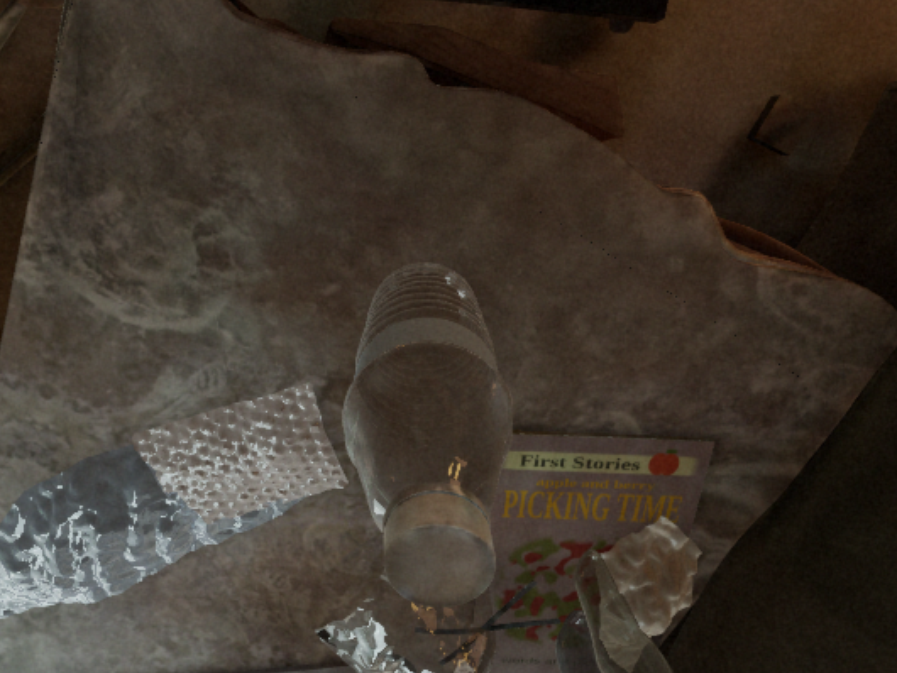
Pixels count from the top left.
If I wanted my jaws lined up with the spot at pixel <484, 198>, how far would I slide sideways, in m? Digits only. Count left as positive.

-0.03

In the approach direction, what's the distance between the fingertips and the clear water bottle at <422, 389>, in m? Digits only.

0.07

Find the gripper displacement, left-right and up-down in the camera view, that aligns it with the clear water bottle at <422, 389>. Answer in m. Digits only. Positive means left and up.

[0.01, 0.02]

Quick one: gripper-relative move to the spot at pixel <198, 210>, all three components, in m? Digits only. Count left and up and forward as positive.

[0.14, 0.06, 0.23]

